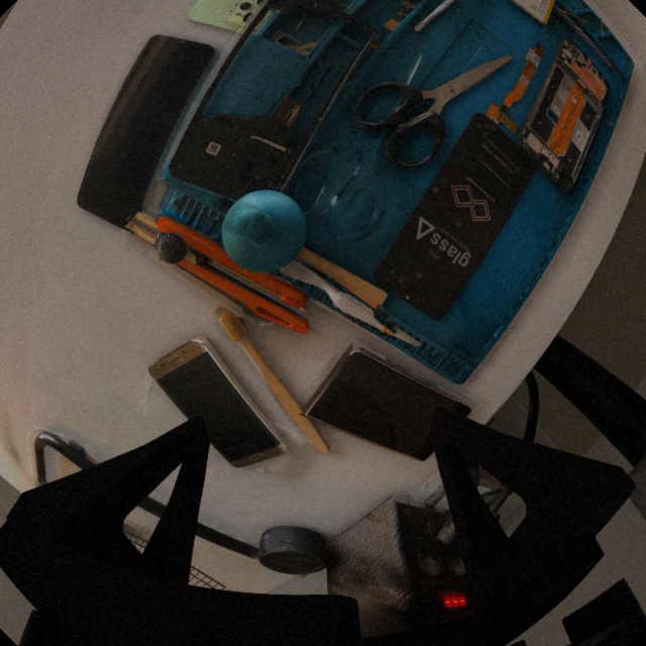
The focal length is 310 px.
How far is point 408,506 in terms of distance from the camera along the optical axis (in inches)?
12.32

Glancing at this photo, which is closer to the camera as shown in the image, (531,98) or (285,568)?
(531,98)

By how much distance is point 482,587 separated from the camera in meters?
0.06

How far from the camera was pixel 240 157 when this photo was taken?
17.6 cm

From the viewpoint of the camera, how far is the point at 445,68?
0.16 meters

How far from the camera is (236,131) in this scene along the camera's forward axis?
0.555 feet

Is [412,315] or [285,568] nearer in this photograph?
[412,315]

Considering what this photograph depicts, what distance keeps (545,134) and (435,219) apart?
0.14m

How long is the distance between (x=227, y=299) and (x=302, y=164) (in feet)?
0.37

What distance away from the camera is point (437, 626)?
0.159 feet

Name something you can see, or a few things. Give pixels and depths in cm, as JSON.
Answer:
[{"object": "black phone", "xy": [395, 399], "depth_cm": 25.2}, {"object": "black replacement screen", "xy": [485, 181], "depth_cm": 19.5}, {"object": "blue suction cup", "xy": [281, 227], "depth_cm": 18.4}]

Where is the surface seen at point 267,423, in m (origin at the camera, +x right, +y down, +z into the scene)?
(-0.051, 0.093, 0.270)

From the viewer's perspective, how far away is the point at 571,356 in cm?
52.0

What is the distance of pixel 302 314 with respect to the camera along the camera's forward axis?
8.95 inches

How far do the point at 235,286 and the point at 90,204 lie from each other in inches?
5.93

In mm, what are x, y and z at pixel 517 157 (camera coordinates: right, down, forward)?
(156, -132, 187)

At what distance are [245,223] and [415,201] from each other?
12.2 centimetres
